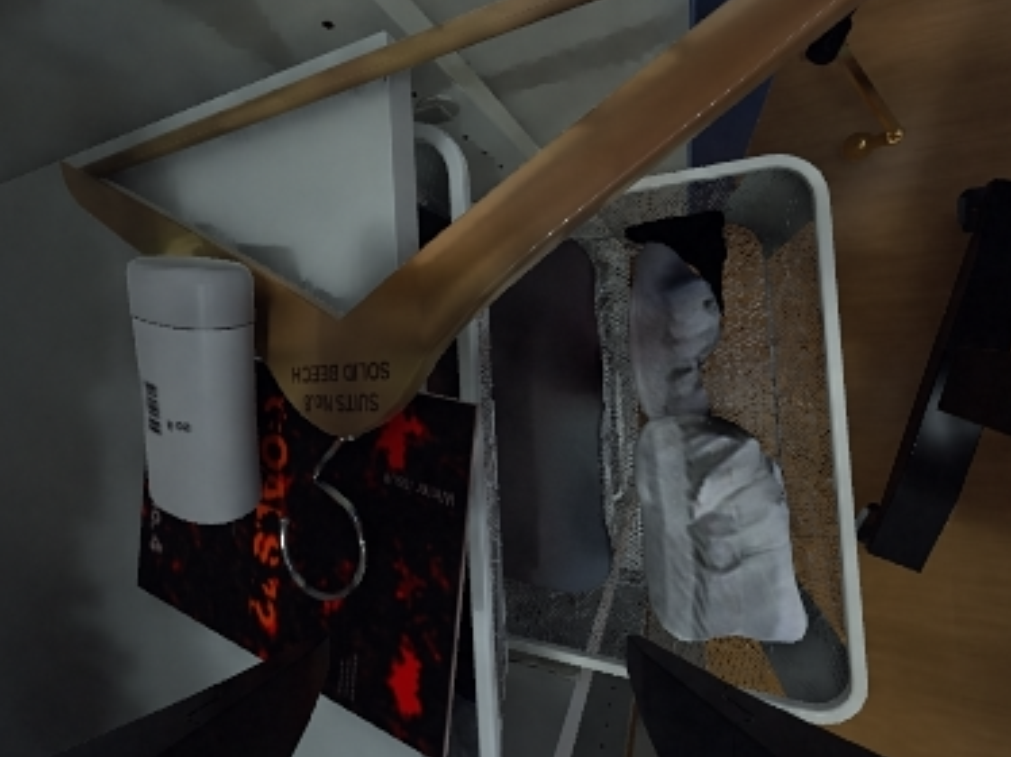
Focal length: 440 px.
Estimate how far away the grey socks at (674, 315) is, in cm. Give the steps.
Actual span: about 15.6 cm
Opposite edges: (674, 252), (674, 413)
Span in pixels = 413 - 252 = 161 px
Distance = focal length * actual span / span in pixels = 440 * 15.6 / 161 = 42.6 cm
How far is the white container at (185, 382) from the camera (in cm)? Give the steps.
Actual span: about 11.0 cm
Opposite edges: (189, 257), (200, 524)
Span in pixels = sqrt((200 - 189)^2 + (524 - 257)^2) = 267 px
Distance = focal length * actual span / span in pixels = 440 * 11.0 / 267 = 18.1 cm
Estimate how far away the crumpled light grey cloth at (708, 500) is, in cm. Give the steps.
Actual span: about 19.5 cm
Opposite edges: (693, 413), (732, 635)
Span in pixels = sqrt((732 - 693)^2 + (635 - 413)^2) = 225 px
Distance = focal length * actual span / span in pixels = 440 * 19.5 / 225 = 38.1 cm
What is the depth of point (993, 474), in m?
0.752
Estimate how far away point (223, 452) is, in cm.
18.1
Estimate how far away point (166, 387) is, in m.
0.176
